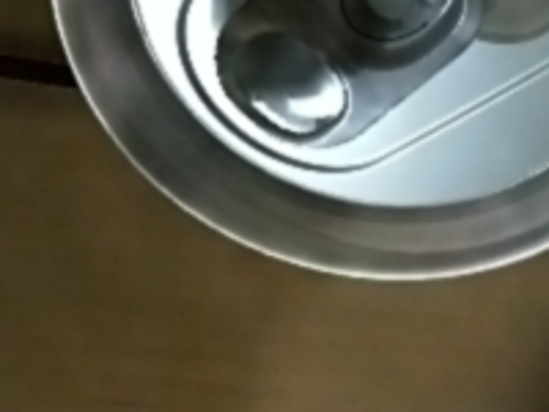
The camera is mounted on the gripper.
The surface at column 487, row 215 and the surface at column 514, row 352 sit about 169mm from each other.
The distance of the surface at column 468, row 141 from the surface at column 399, row 196 is about 9mm.
The surface at column 59, row 201 lies at a distance from the surface at column 209, row 352 of about 48mm.
The surface at column 399, row 196 lies at roughly 116mm from the camera.
The range from the camera to the surface at column 59, row 201 is 275mm.
From the viewpoint of this photo, the surface at column 360, row 385 is 291mm away.
